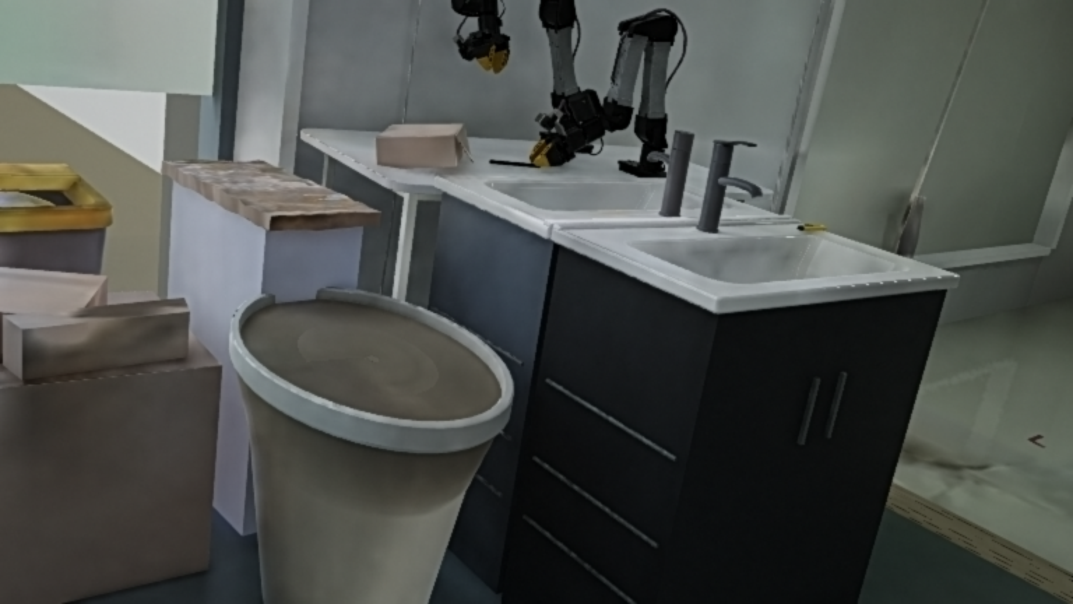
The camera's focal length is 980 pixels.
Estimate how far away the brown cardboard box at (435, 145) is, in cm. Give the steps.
Actual size: about 22.4 cm
Edge pixels: (375, 147), (469, 145)
Apparent size = sqrt((469 - 375)^2 + (147 - 145)^2) = 94 px
Distance from the camera = focal length * actual size / apparent size = 980 * 22.4 / 94 = 233.5 cm
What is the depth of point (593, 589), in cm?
176.9
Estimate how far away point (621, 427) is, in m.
1.673
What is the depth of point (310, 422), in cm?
149.9
